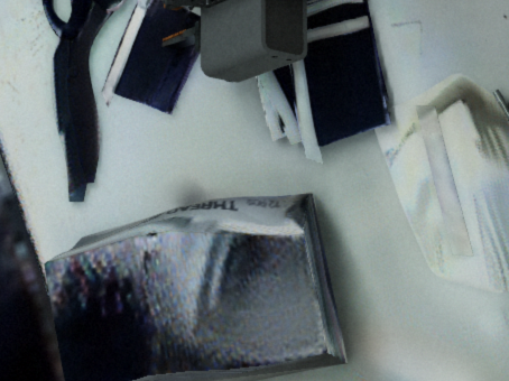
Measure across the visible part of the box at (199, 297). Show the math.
True size ≈ 21.8 cm
Endpoints: (54, 327), (328, 271)
Size in pixels = √((328 - 54)² + (327 - 271)²) = 280 px
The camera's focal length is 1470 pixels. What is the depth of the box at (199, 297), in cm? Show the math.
Distance from the camera = focal length × true size / size in pixels = 1470 × 21.8 / 280 = 114.5 cm
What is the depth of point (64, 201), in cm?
131.1
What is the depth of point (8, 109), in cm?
134.1
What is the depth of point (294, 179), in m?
1.265
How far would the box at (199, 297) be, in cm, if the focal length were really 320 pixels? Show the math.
Distance from the camera = focal length × true size / size in pixels = 320 × 21.8 / 280 = 24.9 cm
